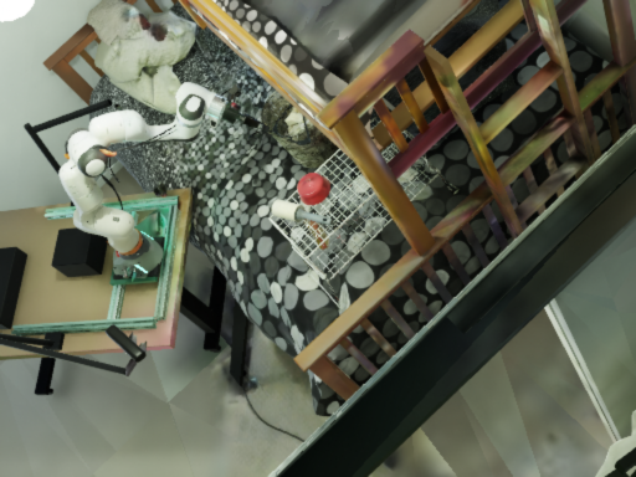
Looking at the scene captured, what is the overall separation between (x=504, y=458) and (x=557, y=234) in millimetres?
2096

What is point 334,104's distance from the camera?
2727 mm

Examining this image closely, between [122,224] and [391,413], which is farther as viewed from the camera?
[122,224]

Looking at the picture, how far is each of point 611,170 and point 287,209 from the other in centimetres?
150.0

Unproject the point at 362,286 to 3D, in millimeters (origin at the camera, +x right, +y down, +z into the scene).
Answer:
(160, 174, 3605)

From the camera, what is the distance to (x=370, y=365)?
376.9 cm

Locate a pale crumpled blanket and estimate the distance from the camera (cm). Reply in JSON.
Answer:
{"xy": [122, 31], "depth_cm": 441.3}

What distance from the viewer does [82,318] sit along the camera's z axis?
13.369 ft

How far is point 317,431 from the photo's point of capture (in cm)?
210.7

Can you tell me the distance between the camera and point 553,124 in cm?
337.6

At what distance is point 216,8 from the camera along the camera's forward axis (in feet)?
10.121

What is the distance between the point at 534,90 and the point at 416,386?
1380 millimetres

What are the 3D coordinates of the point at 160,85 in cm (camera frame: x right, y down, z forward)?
(-69.0, -67.4, 435.2)

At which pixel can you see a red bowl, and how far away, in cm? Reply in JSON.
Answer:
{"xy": [321, 188], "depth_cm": 342.5}

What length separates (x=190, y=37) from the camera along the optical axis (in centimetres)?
441.8

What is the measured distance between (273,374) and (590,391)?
191.2 centimetres

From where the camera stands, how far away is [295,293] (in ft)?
12.324

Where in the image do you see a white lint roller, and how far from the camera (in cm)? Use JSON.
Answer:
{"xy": [299, 214], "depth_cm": 341.2}

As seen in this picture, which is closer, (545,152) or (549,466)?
(545,152)

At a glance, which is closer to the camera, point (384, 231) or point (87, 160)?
point (87, 160)
